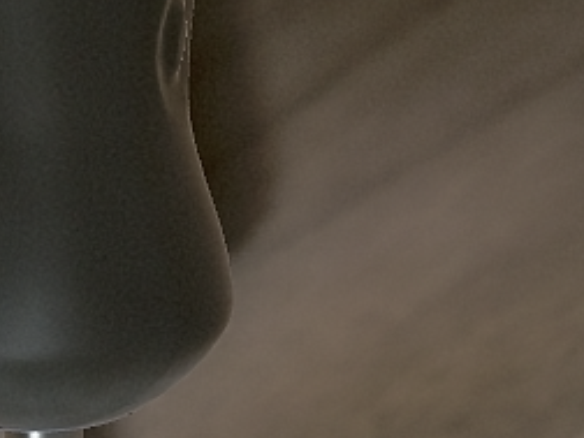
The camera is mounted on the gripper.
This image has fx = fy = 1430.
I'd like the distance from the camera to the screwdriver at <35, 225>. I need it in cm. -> It's 9.2 centimetres away.
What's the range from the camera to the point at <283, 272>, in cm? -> Close to 12.3 centimetres.
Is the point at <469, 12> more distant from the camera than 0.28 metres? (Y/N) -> N.
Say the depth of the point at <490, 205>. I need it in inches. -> 4.9 inches.
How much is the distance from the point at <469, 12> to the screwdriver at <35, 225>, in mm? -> Around 46 millimetres.
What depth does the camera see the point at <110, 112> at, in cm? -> Roughly 9.4 centimetres.
